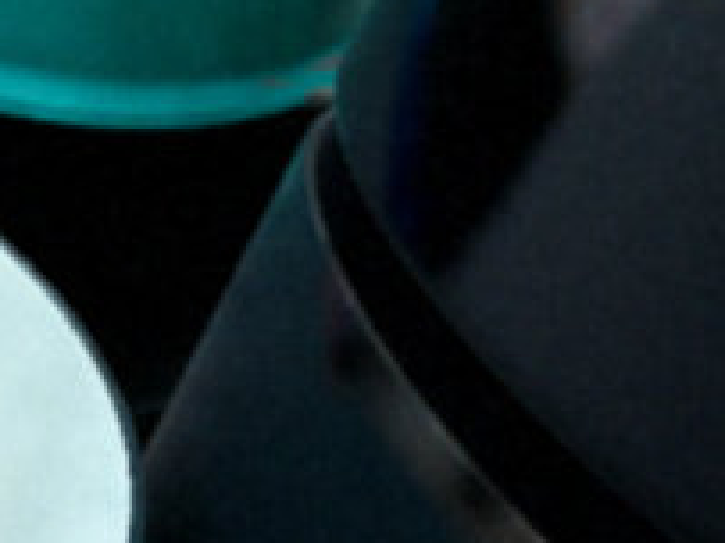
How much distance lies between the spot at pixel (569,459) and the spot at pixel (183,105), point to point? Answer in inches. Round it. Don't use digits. Four inches
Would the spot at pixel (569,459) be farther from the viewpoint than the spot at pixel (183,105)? Yes
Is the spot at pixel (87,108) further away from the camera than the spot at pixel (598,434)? Yes
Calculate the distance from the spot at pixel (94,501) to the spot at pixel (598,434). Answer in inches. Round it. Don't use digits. Two inches
